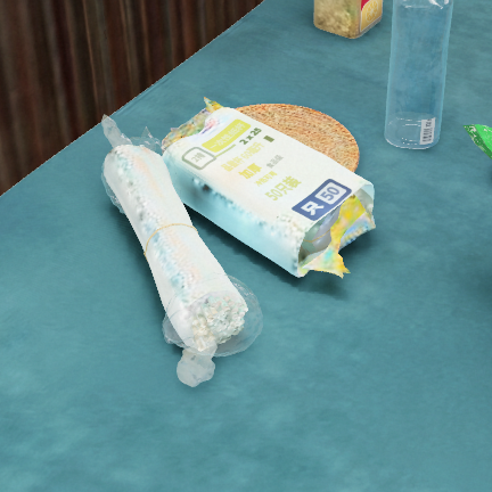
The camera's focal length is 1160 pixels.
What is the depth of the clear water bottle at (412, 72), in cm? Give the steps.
True span ≈ 4.8 cm
Opposite edges: (389, 71), (445, 75)
Span in the image = √((445 - 389)² + (75 - 71)²) = 56 px
Depth = focal length · true span / span in the image = 1160 · 4.8 / 56 = 99.4 cm
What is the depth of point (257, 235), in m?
0.927
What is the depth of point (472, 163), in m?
1.024
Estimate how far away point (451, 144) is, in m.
1.049
